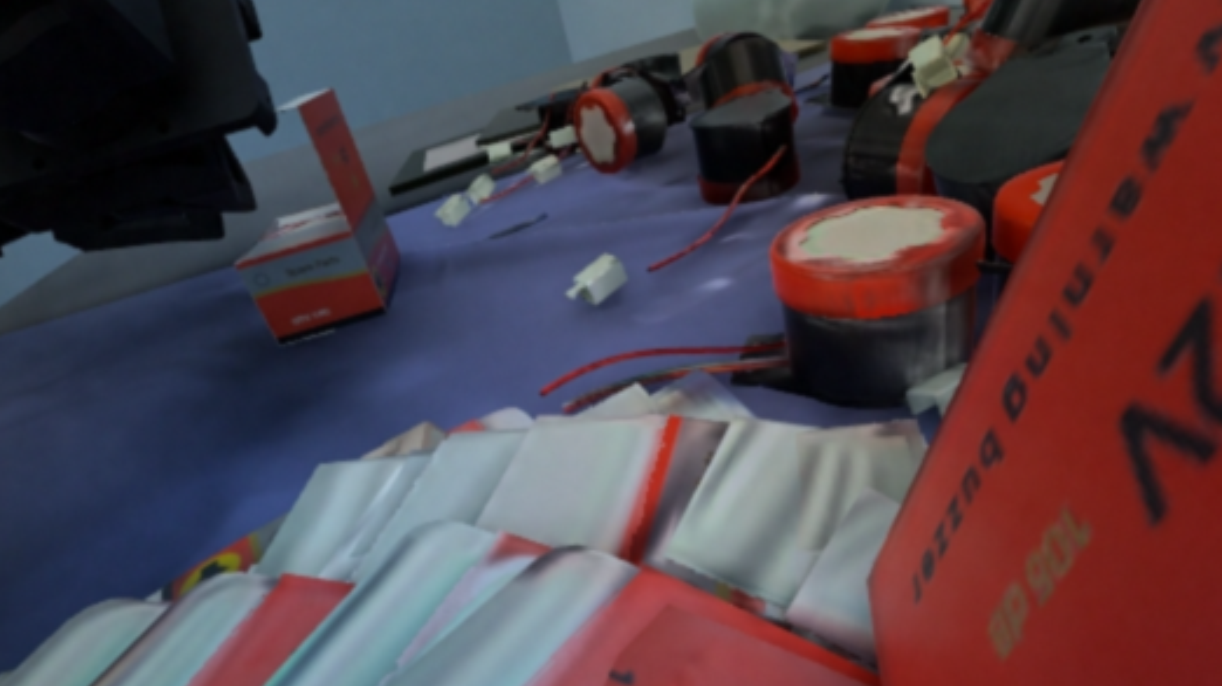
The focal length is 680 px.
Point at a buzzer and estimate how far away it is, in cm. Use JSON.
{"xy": [902, 328], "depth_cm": 16.3}
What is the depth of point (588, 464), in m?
0.124
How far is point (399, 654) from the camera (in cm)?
8.9
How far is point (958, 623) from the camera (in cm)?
5.8
